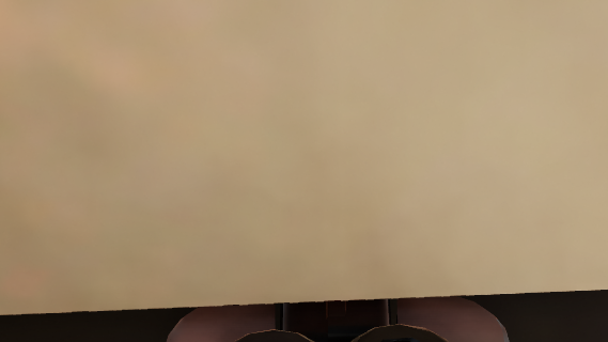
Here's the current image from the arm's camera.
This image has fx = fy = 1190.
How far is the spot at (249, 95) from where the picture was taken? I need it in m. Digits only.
0.110
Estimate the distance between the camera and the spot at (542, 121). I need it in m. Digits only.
0.113
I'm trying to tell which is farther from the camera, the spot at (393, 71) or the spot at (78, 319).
spot at (78, 319)
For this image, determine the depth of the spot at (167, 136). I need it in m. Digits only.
0.112
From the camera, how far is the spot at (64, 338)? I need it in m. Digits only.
0.167
